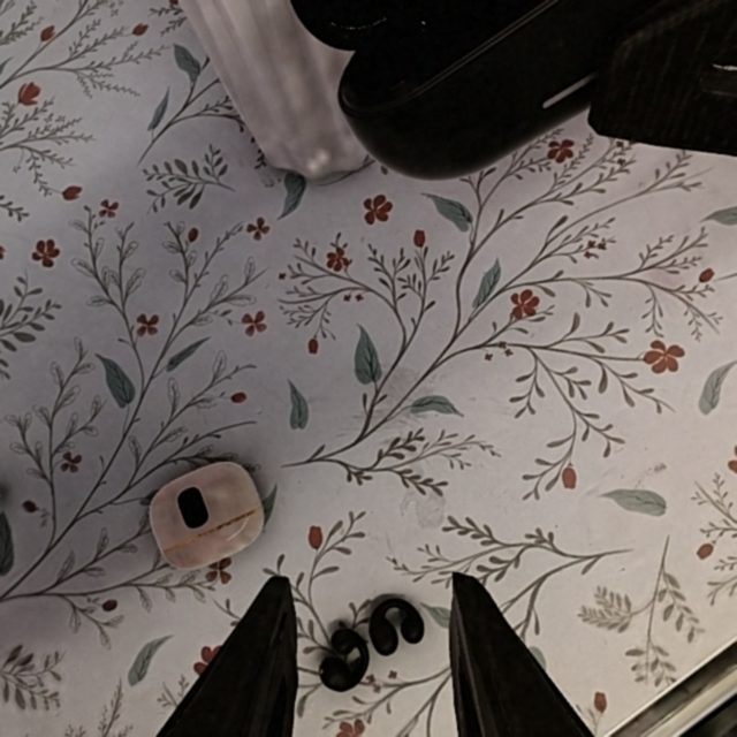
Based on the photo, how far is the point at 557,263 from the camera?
241 millimetres

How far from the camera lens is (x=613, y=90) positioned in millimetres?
68

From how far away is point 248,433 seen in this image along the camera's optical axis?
24.6 centimetres

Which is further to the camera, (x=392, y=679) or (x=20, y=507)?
(x=20, y=507)

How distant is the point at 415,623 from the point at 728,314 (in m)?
0.220

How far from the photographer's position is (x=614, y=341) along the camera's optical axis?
0.234 m

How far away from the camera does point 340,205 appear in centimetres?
25.6

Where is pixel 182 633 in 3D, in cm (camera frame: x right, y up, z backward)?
(-9.7, -13.9, -23.7)

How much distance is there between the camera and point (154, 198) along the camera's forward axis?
10.50 inches

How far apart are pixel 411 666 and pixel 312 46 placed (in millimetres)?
277

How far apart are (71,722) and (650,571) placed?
11.99 inches

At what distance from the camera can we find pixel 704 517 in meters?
0.221

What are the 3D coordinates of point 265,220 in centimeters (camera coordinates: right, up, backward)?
(-5.9, 8.5, -25.9)

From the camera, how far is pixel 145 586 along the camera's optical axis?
9.49 inches

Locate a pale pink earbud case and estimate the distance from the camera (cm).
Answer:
(190, 516), 21.9 cm

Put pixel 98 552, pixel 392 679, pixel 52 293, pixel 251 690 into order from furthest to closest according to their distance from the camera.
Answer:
pixel 52 293 → pixel 98 552 → pixel 392 679 → pixel 251 690

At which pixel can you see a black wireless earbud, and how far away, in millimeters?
[384, 630], 214 millimeters

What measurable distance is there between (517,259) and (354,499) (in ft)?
0.506

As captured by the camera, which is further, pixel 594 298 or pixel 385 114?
pixel 594 298
